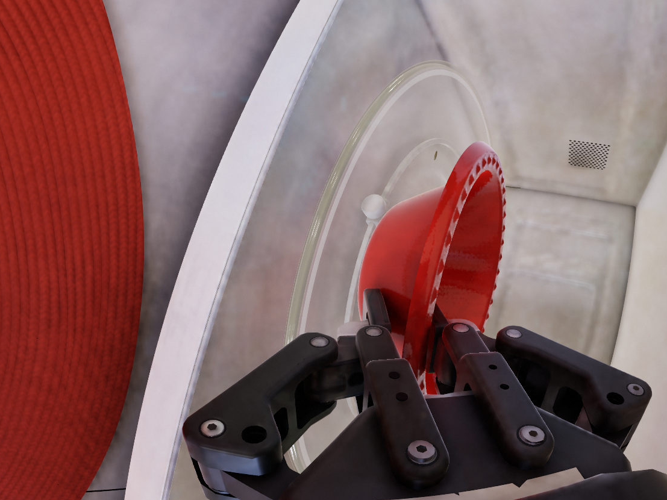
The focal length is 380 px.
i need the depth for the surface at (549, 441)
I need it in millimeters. 67 millimeters
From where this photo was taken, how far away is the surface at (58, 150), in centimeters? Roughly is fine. 13 centimeters
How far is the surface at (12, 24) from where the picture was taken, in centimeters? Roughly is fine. 10 centimeters
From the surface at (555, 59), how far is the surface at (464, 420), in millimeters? 302 millimeters
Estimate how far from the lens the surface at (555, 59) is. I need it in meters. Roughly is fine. 0.25 meters
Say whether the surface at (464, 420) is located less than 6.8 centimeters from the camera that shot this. nope
